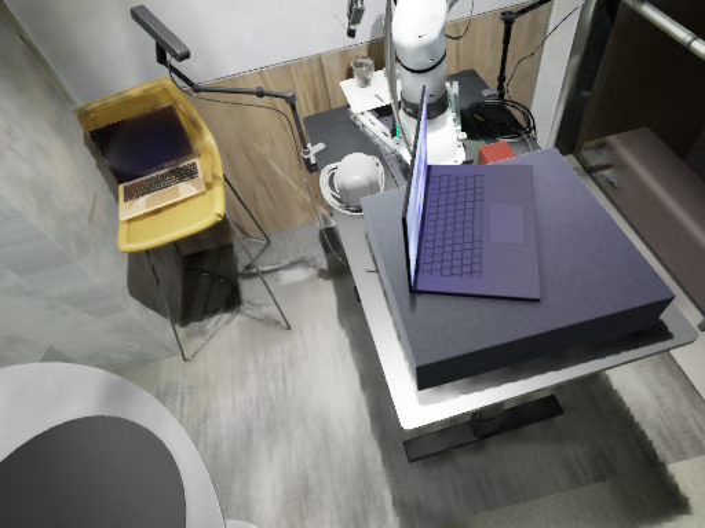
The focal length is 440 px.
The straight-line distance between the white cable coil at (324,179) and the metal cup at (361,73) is 0.39m.
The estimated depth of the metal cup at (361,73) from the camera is 1.37m.
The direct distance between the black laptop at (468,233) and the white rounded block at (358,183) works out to 0.31m.
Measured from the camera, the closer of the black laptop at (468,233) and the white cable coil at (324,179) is the black laptop.
